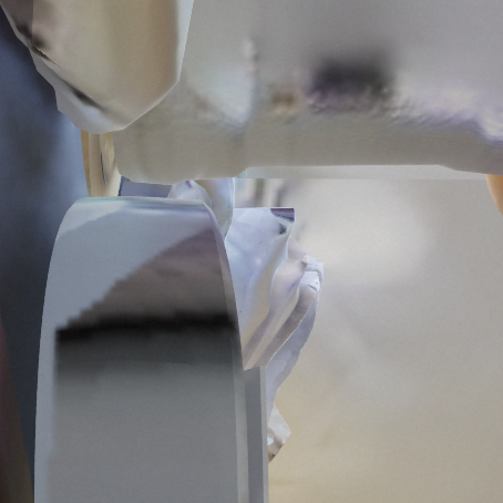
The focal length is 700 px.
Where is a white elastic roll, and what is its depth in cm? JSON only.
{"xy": [174, 472], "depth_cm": 9.3}
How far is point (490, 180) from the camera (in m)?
0.30
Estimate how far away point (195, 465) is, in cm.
9.3
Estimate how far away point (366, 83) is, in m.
0.22
